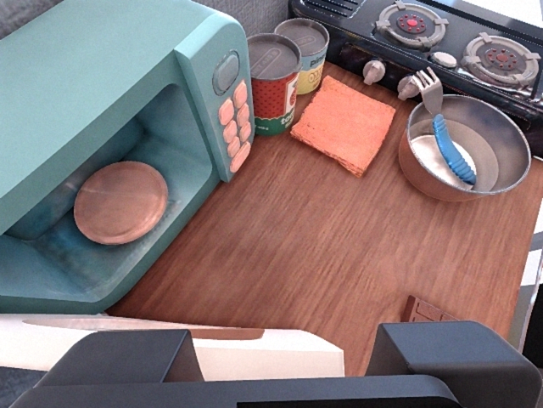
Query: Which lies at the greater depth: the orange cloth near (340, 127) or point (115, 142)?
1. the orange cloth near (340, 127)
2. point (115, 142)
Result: 1. the orange cloth near (340, 127)
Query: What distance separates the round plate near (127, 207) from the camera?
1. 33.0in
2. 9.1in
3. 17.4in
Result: 2. 9.1in
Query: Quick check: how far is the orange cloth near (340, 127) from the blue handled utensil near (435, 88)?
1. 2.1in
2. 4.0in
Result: 2. 4.0in
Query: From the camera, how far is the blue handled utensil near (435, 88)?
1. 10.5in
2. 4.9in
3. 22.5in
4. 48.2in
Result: 1. 10.5in
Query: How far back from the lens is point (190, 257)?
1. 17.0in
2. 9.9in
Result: 2. 9.9in
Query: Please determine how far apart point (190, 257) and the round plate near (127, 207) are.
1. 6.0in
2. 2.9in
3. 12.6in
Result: 2. 2.9in
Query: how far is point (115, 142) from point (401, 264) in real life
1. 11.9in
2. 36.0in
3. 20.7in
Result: 1. 11.9in
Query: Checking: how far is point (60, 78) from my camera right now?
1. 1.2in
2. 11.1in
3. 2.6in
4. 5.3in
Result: 4. 5.3in
